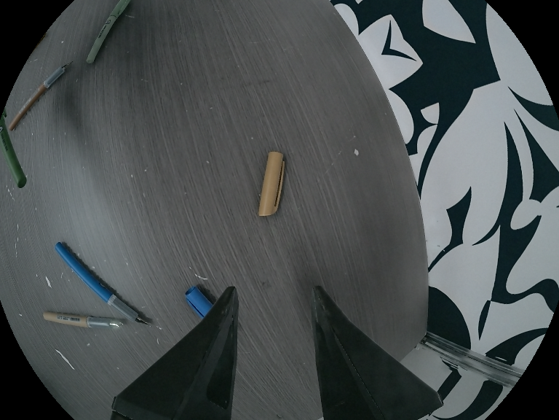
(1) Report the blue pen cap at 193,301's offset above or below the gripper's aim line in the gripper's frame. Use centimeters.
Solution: The gripper's vertical error to the blue pen cap at 193,301, expressed in its own frame, is 5.3 cm down.
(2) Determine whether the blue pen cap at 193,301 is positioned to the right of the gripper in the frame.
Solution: No
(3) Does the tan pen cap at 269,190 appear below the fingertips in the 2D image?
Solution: No.
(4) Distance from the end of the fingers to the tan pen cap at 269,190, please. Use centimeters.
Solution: The fingertips are 9.5 cm from the tan pen cap at 269,190.
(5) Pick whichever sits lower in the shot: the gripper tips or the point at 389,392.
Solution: In the shot, the point at 389,392 appears lower than the gripper tips.
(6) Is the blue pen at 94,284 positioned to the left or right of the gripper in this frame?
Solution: Should be left.
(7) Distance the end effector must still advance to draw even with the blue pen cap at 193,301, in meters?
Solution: 0.030 m.
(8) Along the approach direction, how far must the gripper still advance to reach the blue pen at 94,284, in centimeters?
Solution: 1.2 cm ahead.
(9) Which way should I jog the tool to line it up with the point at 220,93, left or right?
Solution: Pretty sure it's left.
